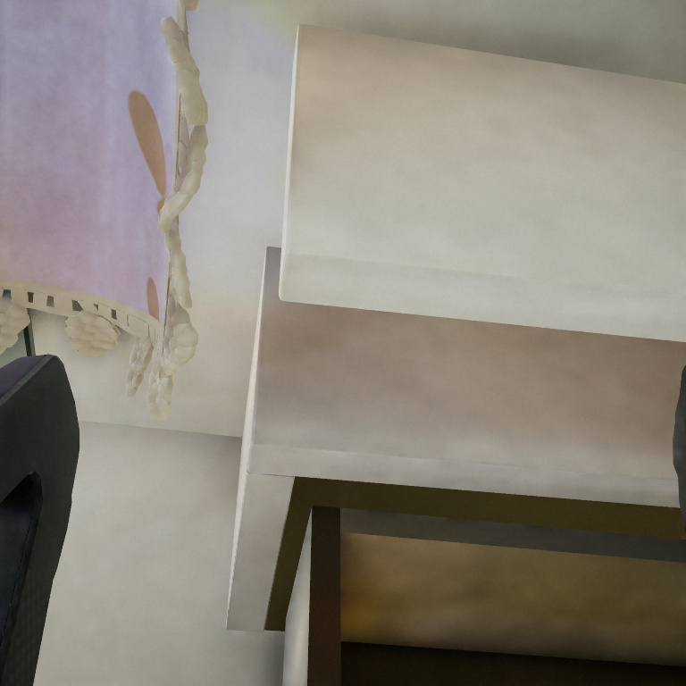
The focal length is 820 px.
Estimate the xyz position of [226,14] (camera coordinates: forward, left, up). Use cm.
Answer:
(26.9, 3.8, 10.7)

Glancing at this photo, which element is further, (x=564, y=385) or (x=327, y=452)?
(x=564, y=385)

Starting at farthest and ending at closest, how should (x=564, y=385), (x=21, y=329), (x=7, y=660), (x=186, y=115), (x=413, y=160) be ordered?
(x=21, y=329) > (x=564, y=385) > (x=413, y=160) > (x=186, y=115) > (x=7, y=660)

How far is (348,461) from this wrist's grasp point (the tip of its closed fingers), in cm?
16.7

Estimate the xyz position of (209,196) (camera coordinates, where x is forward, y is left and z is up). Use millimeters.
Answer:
(317, 51, 56)

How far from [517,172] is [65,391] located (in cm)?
15.7

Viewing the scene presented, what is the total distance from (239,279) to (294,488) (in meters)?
0.112

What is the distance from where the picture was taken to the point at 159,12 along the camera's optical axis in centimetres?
24.4

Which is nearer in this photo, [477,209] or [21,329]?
[477,209]

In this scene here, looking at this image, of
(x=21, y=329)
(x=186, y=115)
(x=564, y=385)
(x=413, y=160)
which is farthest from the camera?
(x=21, y=329)

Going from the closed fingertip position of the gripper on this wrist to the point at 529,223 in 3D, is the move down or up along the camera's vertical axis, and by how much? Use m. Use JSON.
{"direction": "up", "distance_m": 0.035}

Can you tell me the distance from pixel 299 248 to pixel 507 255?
5.0cm

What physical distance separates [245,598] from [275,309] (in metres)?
0.115

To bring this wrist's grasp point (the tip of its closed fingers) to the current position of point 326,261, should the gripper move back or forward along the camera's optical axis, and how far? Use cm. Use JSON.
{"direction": "forward", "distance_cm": 8.4}

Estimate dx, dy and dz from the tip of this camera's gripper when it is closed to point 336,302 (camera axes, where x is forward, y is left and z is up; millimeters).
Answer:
(92, 6, 15)

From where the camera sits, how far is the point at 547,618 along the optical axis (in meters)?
0.323

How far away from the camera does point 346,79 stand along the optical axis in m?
0.248

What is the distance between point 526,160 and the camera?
0.754ft

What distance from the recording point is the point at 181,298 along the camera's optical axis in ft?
0.755

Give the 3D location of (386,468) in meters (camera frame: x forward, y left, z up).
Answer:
(0.269, -0.014, -0.041)

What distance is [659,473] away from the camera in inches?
10.90

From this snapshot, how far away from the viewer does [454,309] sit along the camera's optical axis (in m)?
0.196

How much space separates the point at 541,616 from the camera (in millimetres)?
322

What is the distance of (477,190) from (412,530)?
128 mm

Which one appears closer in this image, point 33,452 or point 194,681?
point 33,452

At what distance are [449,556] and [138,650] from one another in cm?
13.3

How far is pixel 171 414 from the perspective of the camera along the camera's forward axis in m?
0.402
